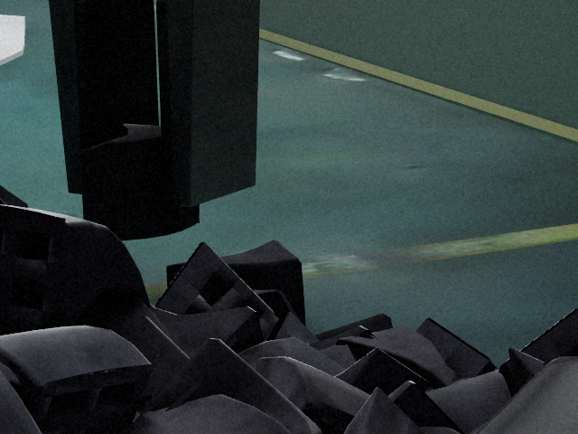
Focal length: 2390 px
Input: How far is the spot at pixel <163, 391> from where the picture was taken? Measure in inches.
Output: 12.8
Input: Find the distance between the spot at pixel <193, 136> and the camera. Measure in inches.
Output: 18.9
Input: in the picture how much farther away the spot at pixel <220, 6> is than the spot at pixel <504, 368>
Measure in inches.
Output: 4.8
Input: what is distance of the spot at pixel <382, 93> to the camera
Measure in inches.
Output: 28.7
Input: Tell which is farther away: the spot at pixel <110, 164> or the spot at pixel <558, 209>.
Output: spot at pixel <558, 209>
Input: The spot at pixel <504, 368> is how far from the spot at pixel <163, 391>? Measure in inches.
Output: 2.4
